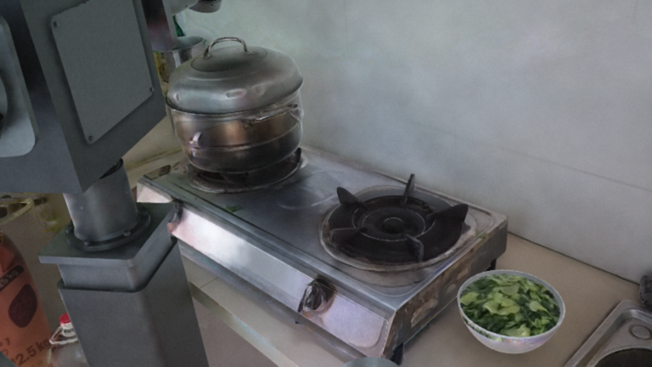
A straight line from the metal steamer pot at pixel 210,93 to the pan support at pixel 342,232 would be 36.9 centimetres long.
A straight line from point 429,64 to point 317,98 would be 37.8 centimetres long.
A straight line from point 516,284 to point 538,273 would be 19.4 centimetres long.
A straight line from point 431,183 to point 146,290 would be 64.9 centimetres long.
